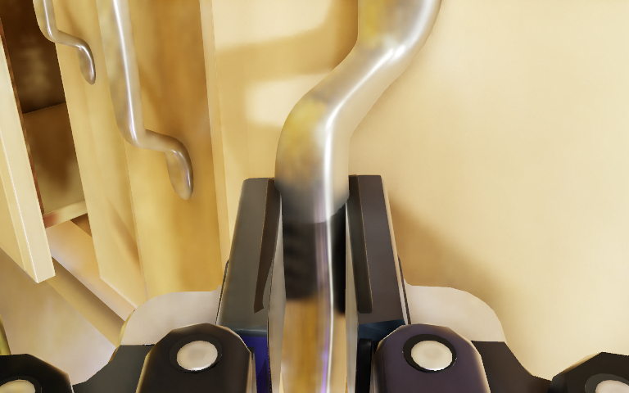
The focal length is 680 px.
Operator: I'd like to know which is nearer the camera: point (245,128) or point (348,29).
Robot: Point (348,29).
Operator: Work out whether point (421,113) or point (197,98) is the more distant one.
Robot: Point (197,98).
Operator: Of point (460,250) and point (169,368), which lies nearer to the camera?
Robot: Point (169,368).
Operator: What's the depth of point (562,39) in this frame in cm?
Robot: 9.1 cm.
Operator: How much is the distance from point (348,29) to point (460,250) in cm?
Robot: 4.3 cm.
